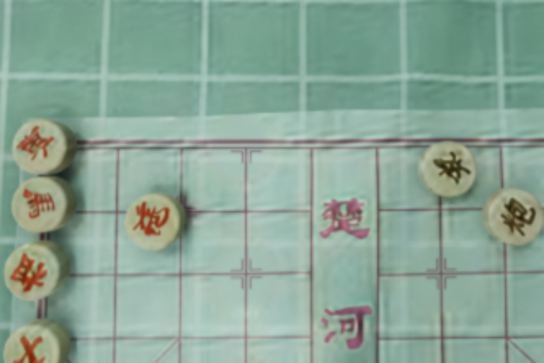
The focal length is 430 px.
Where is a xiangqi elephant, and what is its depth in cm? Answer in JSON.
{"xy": [40, 260], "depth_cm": 19.1}
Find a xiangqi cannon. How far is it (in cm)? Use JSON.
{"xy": [162, 215], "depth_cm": 19.3}
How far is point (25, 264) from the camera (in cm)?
19.1
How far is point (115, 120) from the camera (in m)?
0.207
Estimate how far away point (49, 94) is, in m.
0.209
